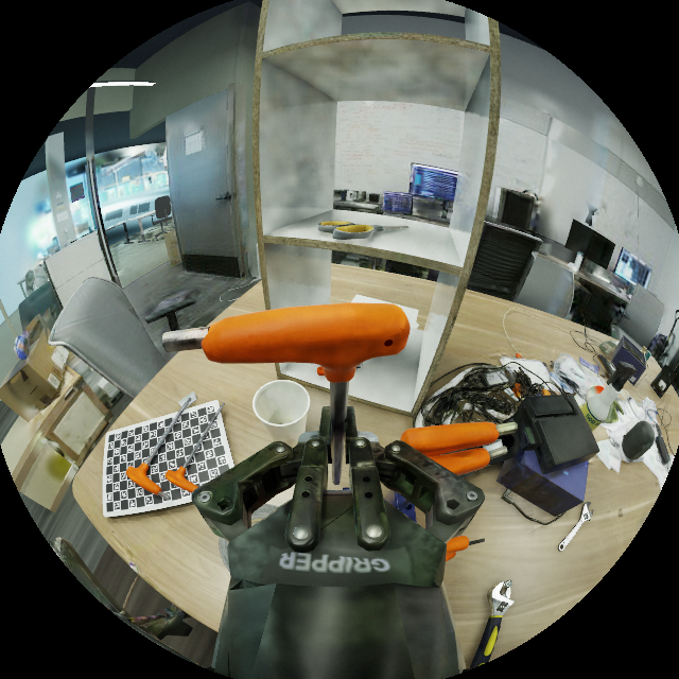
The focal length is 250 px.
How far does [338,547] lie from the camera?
65mm

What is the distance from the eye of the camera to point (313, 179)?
42.2 centimetres

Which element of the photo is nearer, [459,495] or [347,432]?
[459,495]

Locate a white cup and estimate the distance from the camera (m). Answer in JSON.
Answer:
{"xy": [285, 420], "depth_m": 0.439}

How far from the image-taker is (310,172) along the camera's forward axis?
40.0cm

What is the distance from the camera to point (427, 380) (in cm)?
39.4

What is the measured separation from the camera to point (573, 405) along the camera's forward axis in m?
0.323

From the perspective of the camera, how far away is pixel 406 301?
83.4 centimetres

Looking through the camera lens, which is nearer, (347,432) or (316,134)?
(347,432)

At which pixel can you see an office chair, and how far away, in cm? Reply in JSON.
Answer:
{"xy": [117, 328], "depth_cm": 56.9}

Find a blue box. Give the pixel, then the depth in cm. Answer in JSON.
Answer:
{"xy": [549, 495], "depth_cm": 25.5}

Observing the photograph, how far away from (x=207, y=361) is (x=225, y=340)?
1.824 ft

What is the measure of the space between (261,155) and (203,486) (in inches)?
14.77

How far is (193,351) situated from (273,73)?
64.7 cm

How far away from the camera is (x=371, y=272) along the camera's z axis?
1.026 metres

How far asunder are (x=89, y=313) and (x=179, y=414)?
0.445m

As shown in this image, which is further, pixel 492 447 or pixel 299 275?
pixel 299 275

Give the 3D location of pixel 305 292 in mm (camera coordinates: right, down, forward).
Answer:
(-78, -107, 542)

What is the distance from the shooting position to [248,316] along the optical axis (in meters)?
0.097

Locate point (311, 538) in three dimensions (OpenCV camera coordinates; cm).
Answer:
(-1.0, 6.8, 6.4)
